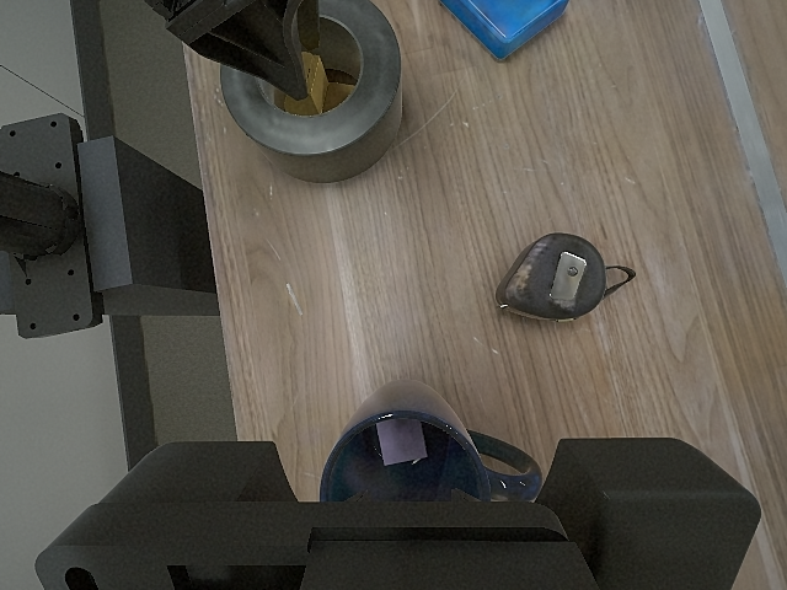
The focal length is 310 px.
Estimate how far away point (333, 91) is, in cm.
25.6
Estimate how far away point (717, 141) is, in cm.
25.7
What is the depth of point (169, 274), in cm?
31.9
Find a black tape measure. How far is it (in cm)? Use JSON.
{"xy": [544, 290], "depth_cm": 21.8}
